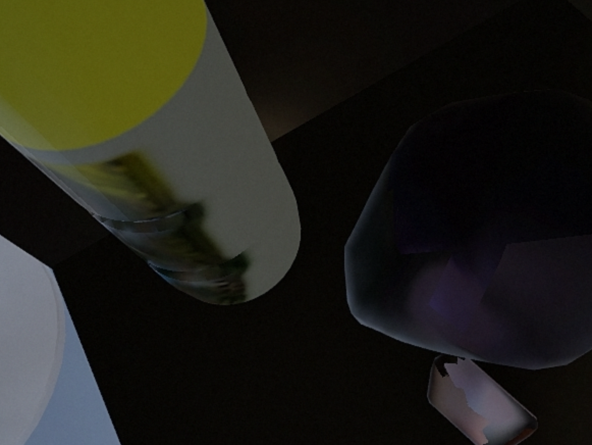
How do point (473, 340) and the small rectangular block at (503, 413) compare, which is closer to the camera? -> The nearer one is point (473, 340).
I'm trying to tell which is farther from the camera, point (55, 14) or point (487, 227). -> That's point (487, 227).
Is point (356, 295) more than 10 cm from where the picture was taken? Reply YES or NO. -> YES
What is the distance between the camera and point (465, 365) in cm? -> The depth is 26.3 cm.
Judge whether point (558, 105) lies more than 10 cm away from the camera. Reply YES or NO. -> YES
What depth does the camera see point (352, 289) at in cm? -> Maybe 25.0 cm.
